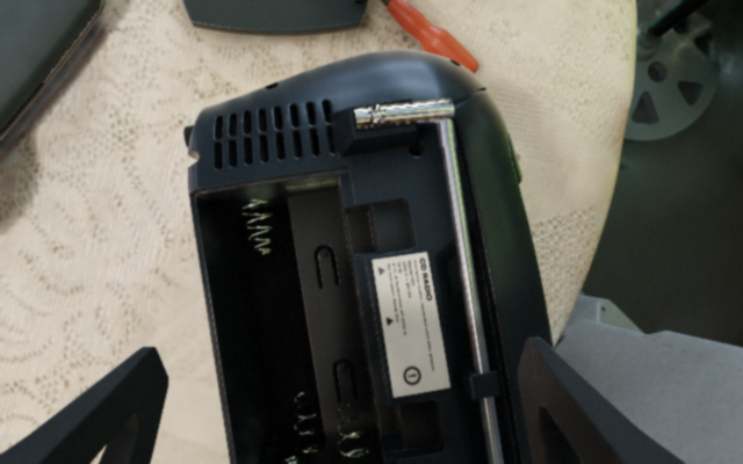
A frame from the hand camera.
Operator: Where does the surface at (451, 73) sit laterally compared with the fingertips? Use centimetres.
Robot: About 4 centimetres to the right, I think.
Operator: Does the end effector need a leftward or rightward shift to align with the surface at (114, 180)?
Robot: Left.
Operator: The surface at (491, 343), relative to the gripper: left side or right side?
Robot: Right.
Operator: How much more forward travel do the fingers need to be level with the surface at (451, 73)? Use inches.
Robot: 5 inches.
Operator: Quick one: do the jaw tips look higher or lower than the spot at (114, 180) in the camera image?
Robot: The jaw tips are lower in the camera image.
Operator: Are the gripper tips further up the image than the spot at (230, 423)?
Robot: Yes.
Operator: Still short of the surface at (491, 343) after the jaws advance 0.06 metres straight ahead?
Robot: No.
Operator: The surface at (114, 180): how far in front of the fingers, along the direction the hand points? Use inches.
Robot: The surface at (114, 180): 9 inches.
